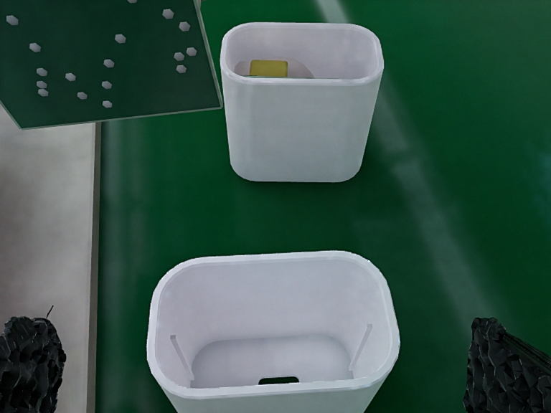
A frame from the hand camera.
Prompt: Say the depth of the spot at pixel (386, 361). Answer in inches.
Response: approx. 3.2 inches

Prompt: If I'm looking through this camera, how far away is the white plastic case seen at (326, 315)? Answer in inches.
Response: approx. 4.6 inches

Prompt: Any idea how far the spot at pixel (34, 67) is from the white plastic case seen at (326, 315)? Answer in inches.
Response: approx. 3.2 inches

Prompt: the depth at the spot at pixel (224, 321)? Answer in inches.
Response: approx. 4.6 inches

